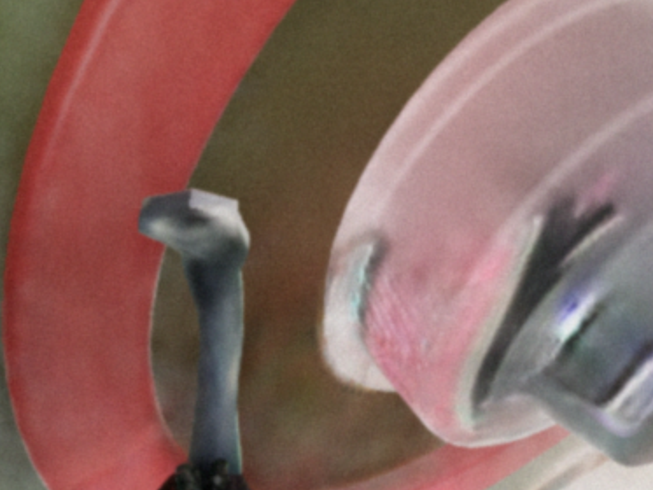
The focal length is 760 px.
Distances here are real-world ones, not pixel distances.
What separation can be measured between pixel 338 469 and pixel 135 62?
0.16m

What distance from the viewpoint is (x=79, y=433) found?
5.56 inches

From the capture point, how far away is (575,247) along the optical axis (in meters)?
0.14

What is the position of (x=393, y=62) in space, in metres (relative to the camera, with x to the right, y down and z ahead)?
(0.012, -0.033, 0.140)

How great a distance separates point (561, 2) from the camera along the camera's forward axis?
152 millimetres

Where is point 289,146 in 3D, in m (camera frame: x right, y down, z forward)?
(-0.007, -0.018, 0.136)

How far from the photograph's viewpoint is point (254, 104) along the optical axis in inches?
4.96

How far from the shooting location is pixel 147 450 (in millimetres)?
158

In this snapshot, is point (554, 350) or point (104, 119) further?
point (554, 350)

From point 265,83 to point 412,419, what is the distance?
14.1 cm

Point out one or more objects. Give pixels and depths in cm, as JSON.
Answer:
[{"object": "long thin rod", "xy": [223, 235], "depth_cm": 6.9}]

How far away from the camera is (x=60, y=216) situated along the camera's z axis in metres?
0.11

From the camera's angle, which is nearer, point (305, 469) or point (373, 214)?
point (373, 214)

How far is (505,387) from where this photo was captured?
0.541 ft

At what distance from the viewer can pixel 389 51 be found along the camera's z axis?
138mm

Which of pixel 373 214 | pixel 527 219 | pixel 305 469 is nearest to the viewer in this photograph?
pixel 527 219

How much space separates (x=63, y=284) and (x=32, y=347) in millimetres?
13

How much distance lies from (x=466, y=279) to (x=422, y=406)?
0.121ft
